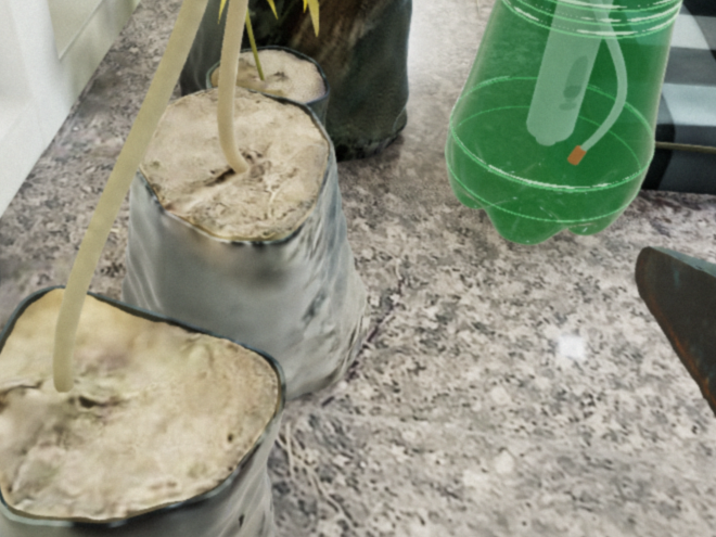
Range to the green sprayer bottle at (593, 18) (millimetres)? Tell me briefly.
The camera is 363 millimetres from the green sprayer bottle at (593, 18).
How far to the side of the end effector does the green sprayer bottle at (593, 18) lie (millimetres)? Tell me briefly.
Best guess: 144 millimetres to the right.
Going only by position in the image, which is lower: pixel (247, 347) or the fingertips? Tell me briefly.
Pixel (247, 347) is lower in the image.
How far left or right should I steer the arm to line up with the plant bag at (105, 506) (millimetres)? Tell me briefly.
Roughly 54 millimetres to the left for the plant bag at (105, 506).
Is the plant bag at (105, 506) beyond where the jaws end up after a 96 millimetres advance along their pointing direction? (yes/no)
No
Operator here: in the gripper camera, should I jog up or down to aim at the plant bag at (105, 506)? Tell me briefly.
Down.
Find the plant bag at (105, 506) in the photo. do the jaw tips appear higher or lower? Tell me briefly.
The jaw tips are higher in the photo.
